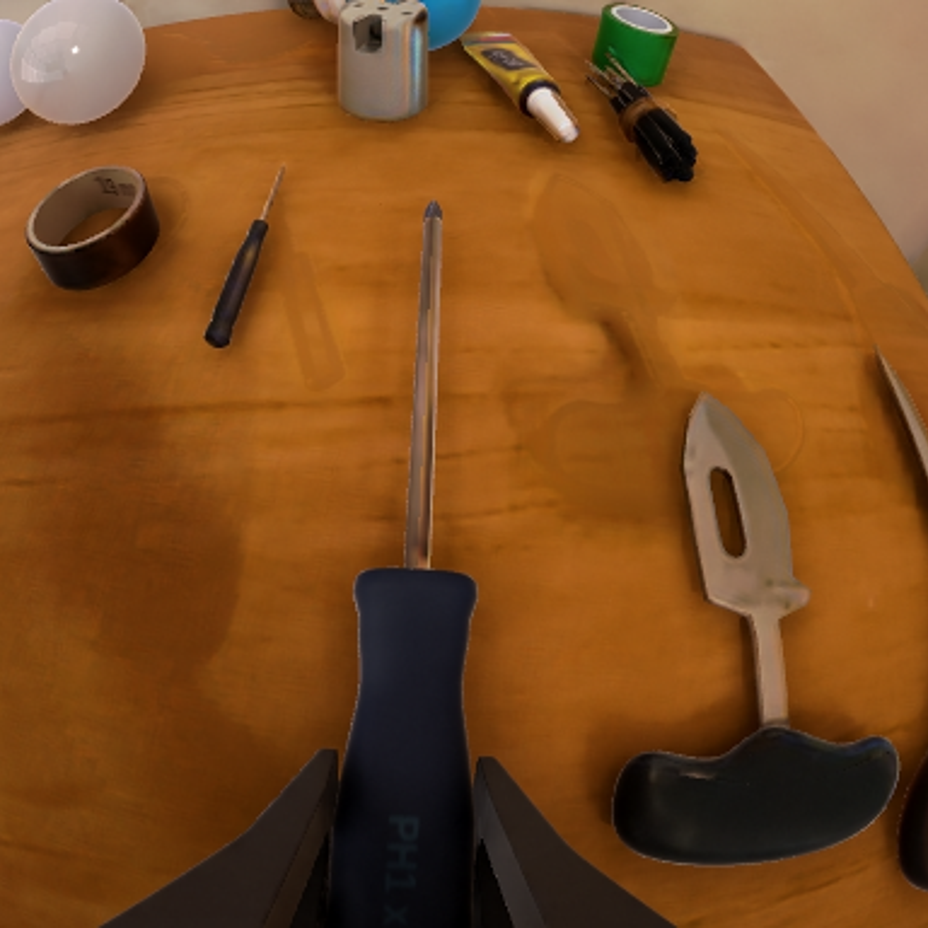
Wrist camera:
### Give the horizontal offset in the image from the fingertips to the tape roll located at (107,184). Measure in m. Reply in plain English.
From here, 0.104 m to the left.

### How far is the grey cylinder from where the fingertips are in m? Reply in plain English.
About 0.216 m straight-line.

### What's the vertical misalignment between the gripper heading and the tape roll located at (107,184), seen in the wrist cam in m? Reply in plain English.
Shift 0.123 m up to line up.

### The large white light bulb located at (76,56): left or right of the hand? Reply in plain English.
Going by the photo, left.

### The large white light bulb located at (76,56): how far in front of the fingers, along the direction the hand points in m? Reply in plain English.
Around 0.126 m to go.

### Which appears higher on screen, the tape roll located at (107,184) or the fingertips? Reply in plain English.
In the camera image, the tape roll located at (107,184) appears higher than the fingertips.

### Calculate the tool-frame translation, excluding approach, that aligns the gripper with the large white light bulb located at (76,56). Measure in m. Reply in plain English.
You'd move 0.127 m to the left and 0.180 m up.

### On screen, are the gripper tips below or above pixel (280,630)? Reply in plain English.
The gripper tips appear below pixel (280,630) in the frame.

